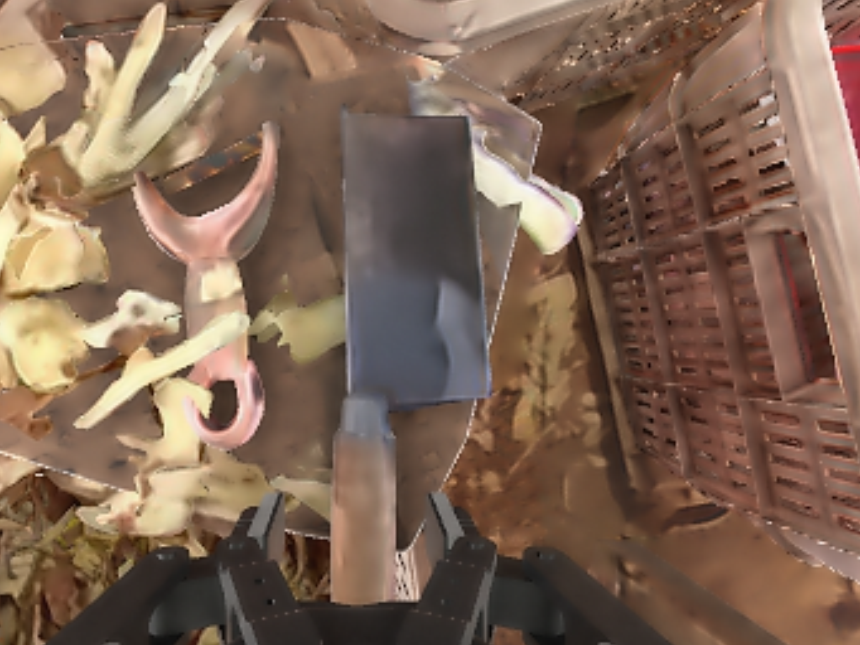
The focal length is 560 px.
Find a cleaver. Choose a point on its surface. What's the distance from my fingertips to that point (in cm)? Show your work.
Where the fingertips would meet: at (355, 524), depth ≈ 20.2 cm
Cleaver: at (397, 296), depth ≈ 24.4 cm
Forward = object depth − fingertip depth = 24.4 − 20.2 = 4.2 cm
Right of the fingertips ≈ 1.9 cm
Down from the fingertips ≈ -8.2 cm
Straight-line distance = √(forward² + right² + down²) = √(4.2² + 1.9² + (-8.2)²) = 9.4 cm
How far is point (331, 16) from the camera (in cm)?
26.4
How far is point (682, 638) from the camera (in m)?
0.379
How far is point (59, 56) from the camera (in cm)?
25.2
